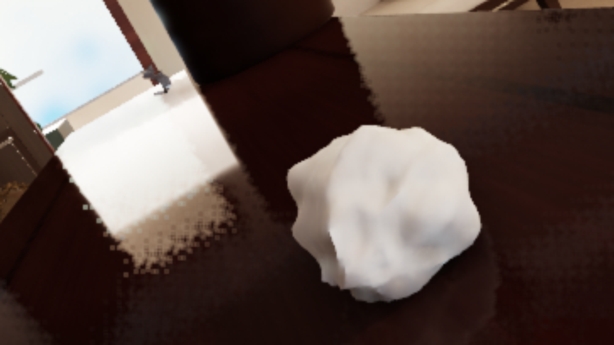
> What's the depth of the spot at (332, 68) in this frame, in inches? A rough figure will do. Say it as you would aloud.
Fifteen inches.
> How far is the spot at (122, 205) away from the crumpled white paper near (379, 217), in inches? A rough figure will do. Say it as you would aloud.
Ten inches.
> From where this photo was taken, how far away is the crumpled white paper near (379, 217), in inches? A rough figure will do. Say it as you would aloud.
Five inches.
> The spot at (122, 205): less than 20 inches from camera? (yes/no)
Yes.
> what is distance of the spot at (604, 48) to the camera
(Unit: inches) A rough figure will do. Say it as you would aloud.
Nine inches.
